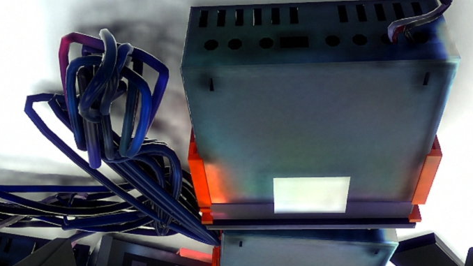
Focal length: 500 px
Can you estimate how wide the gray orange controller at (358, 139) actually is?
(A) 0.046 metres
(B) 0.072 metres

B

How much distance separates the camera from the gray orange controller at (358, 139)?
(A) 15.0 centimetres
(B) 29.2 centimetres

A

